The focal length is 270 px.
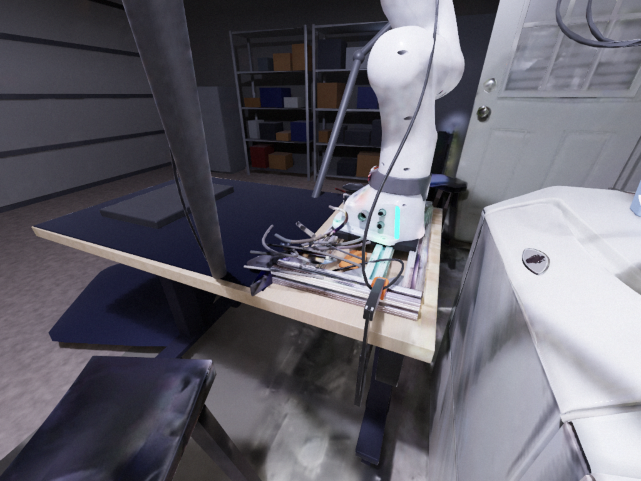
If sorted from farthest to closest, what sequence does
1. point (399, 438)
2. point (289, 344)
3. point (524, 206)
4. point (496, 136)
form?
point (496, 136), point (289, 344), point (399, 438), point (524, 206)

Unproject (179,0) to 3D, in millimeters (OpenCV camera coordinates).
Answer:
(-75, -129, 144)

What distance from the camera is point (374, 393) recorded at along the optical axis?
0.911 meters

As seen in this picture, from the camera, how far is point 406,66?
0.406 m

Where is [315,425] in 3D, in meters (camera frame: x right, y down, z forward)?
(-0.018, 0.704, 1.018)

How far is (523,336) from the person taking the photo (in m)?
0.410

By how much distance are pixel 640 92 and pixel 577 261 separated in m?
1.623

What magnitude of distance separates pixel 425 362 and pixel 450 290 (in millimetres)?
633

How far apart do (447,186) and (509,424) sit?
1637 millimetres

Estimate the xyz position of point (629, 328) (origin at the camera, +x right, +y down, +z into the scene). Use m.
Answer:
(0.372, 0.106, 0.322)

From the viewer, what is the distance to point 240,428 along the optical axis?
1.010 meters

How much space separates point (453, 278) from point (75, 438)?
1.922 m

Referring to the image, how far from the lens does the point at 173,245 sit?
2.204 ft

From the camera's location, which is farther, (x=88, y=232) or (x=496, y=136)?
(x=496, y=136)

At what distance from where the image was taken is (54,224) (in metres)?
0.780

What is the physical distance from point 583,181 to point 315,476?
2014 millimetres

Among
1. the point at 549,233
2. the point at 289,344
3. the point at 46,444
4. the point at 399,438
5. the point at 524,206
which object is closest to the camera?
the point at 46,444

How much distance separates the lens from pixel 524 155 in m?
1.624

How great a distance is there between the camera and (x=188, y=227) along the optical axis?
2.496 ft

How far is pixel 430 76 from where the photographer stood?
43.4cm

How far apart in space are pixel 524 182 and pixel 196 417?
2.045 metres

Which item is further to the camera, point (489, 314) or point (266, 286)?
point (489, 314)

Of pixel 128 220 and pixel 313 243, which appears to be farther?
pixel 128 220
